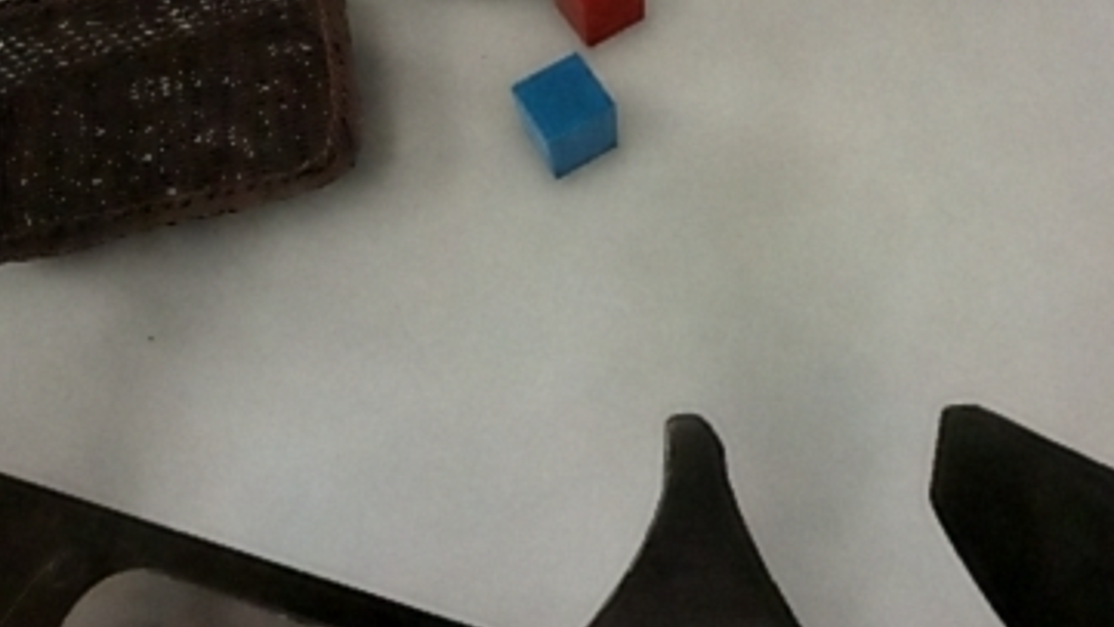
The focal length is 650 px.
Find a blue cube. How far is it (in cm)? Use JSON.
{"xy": [566, 134], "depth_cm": 39.4}
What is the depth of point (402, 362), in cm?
39.9
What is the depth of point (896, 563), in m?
0.346
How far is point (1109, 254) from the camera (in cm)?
40.1
